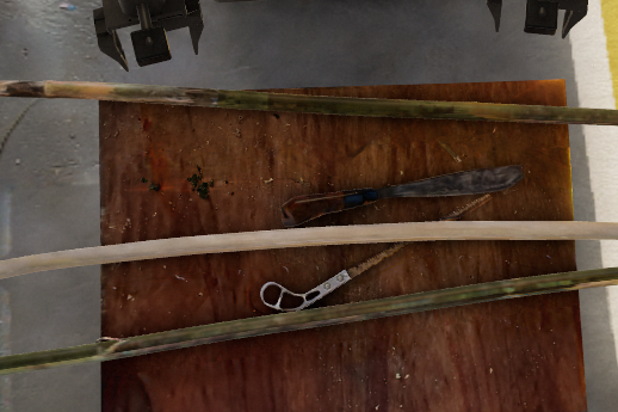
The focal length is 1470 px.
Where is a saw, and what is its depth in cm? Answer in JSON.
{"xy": [362, 268], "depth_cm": 213.2}
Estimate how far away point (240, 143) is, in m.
2.15
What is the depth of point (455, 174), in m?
2.17
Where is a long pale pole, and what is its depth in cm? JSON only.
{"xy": [327, 237], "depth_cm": 210.7}
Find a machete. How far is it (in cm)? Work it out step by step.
Location: (320, 204)
Edges: (281, 213), (522, 172)
Size in the image = √((522 − 281)² + (213 − 172)²) = 244 px
Physical size ≈ 35.9 cm
Depth = focal length × physical size / size in the image = 1470 × 35.9 / 244 = 216.3 cm
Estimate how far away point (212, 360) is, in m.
2.09
